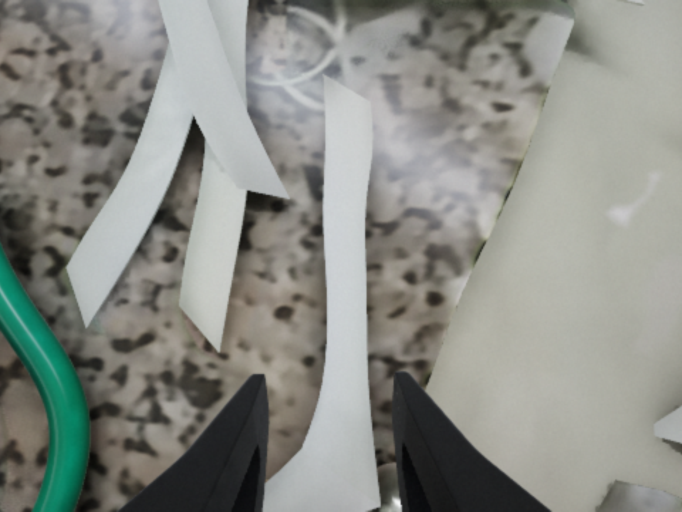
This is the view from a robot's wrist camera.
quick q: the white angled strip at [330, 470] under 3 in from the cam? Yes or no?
no
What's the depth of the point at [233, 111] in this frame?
The point at [233, 111] sits about 14.1 cm away.
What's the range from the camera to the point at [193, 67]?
Close to 13.8 cm.
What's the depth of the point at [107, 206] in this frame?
14.8 cm or so.
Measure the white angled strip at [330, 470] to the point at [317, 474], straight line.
roughly 0.4 cm
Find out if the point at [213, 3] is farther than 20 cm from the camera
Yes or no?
no
